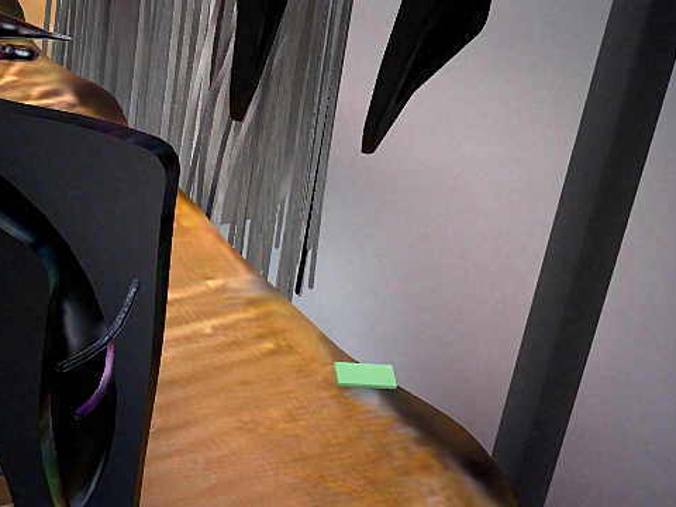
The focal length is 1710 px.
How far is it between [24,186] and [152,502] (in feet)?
0.409

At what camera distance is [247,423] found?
1.526ft

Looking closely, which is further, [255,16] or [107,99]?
[107,99]

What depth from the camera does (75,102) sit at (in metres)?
0.600

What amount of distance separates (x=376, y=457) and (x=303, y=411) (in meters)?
0.026

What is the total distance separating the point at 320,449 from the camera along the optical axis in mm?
461

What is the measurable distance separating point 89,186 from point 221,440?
0.145 metres

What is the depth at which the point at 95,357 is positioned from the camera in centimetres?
33.6

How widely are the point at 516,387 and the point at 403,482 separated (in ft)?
3.208

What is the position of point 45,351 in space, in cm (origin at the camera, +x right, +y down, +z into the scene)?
(-5.1, 1.7, 29.7)

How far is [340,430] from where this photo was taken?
1.539 feet

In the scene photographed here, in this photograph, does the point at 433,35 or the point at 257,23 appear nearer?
the point at 257,23

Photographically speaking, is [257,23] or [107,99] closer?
[257,23]

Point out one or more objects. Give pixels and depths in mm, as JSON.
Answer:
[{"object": "soldering iron", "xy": [6, 26], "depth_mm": 439}, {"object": "thin light green block", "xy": [361, 379], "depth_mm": 485}]

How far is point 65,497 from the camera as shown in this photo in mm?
319

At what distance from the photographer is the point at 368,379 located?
486mm

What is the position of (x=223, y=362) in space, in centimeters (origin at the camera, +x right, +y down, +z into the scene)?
(-3.3, 3.1, 48.7)

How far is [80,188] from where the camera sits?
329 mm
